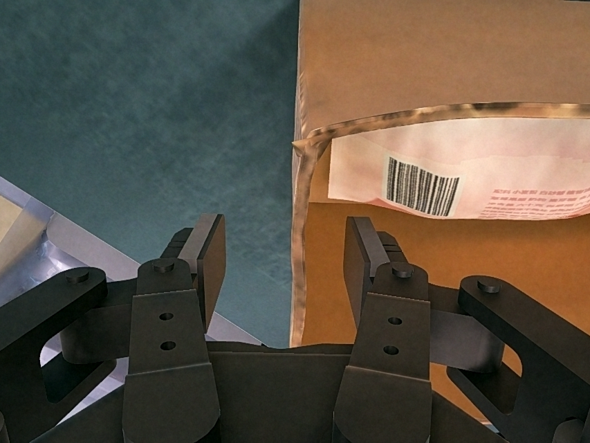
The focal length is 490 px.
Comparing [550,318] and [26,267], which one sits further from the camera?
[26,267]

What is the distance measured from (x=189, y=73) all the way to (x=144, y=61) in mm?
24

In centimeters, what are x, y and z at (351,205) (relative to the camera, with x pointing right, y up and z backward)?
(3.5, 1.0, -30.2)

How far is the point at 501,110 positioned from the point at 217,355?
2.97 inches

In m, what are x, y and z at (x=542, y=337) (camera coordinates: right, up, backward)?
(0.046, -0.022, -0.092)

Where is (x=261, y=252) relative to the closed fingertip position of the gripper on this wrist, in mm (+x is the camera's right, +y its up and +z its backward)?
(-20, -13, -188)

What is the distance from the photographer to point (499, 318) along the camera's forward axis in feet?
0.324

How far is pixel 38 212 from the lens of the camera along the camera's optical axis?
542 mm

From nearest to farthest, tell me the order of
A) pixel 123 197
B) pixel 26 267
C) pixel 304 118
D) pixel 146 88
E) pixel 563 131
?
pixel 304 118 → pixel 563 131 → pixel 146 88 → pixel 123 197 → pixel 26 267

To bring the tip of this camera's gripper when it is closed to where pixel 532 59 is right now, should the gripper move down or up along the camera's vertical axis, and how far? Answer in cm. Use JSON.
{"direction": "up", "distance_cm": 5.6}

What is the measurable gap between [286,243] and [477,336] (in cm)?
23.3

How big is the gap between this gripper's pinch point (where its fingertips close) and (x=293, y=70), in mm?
128

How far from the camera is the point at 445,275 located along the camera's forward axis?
0.256 m

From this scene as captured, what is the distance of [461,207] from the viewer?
25.1 cm

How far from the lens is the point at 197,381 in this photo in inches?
2.63

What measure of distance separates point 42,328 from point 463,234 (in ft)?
0.778

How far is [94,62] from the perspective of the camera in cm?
25.2

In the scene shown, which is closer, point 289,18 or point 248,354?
point 248,354

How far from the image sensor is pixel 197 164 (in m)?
0.294

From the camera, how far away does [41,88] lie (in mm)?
263

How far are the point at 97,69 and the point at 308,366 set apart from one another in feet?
0.743

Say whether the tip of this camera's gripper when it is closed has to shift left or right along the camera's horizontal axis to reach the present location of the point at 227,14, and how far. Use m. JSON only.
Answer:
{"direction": "left", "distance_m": 0.029}

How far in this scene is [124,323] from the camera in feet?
0.362

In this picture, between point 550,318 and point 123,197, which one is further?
point 123,197

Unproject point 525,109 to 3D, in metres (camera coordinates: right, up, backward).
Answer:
(0.048, 0.023, -0.102)

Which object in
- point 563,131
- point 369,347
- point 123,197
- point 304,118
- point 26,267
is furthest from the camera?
point 26,267

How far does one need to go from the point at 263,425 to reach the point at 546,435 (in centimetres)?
5.5
